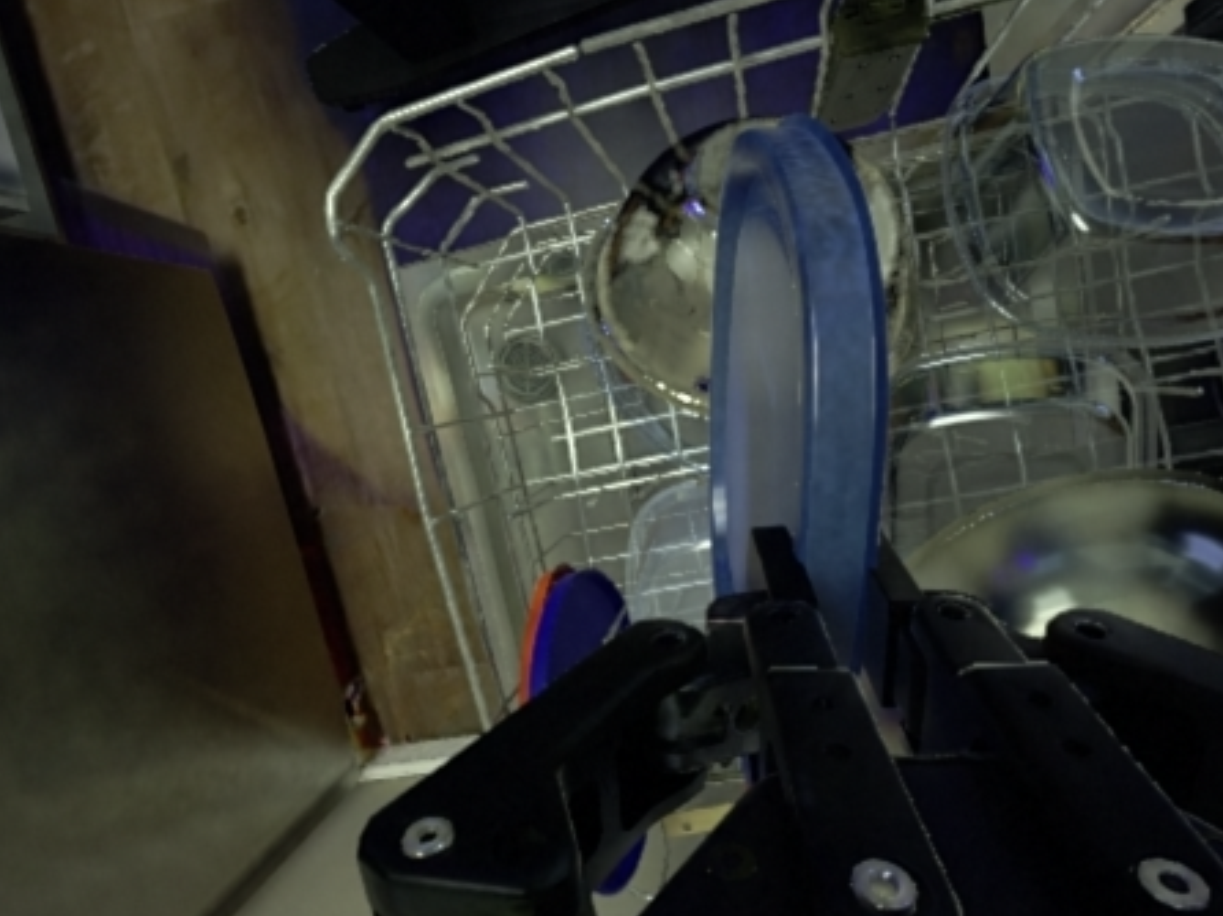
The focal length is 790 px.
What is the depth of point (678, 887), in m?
0.080
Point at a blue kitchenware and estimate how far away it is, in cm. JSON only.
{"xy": [818, 390], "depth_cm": 13.8}
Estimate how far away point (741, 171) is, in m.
0.233
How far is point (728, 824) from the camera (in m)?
0.088
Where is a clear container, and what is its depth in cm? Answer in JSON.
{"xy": [1090, 193], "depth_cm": 36.9}
